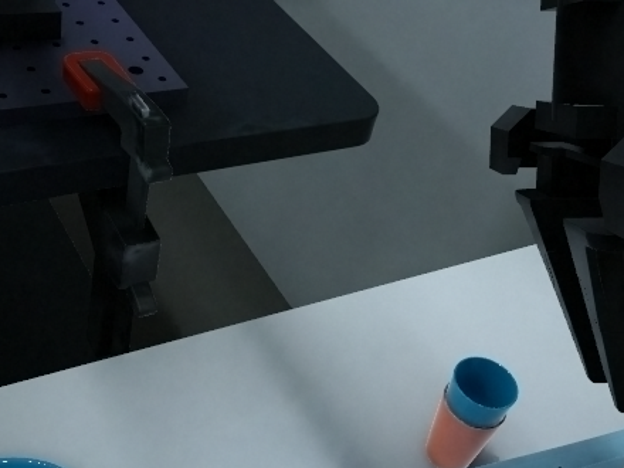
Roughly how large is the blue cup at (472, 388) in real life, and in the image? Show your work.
Actual span ~ 3.8 cm
Edge pixels: (451, 377), (510, 407)
Span in pixels = sqrt((510 - 451)**2 + (407 - 377)**2) = 66 px
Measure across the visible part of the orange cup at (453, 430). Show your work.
Actual span ~ 3.5 cm
Edge pixels: (433, 419), (483, 447)
Span in pixels = sqrt((483 - 433)**2 + (447 - 419)**2) = 57 px
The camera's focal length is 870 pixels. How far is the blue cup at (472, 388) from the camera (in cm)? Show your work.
Depth = focal length * actual span / span in pixels = 870 * 3.8 / 66 = 50.1 cm
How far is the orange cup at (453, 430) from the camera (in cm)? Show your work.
Depth = focal length * actual span / span in pixels = 870 * 3.5 / 57 = 53.4 cm
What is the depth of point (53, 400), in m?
0.514
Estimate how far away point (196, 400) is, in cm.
54.1
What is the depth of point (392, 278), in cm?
128.9
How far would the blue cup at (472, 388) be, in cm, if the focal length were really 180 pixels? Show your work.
Depth = focal length * actual span / span in pixels = 180 * 3.8 / 66 = 10.4 cm
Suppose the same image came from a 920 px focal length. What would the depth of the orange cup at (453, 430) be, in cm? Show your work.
Depth = focal length * actual span / span in pixels = 920 * 3.5 / 57 = 56.5 cm
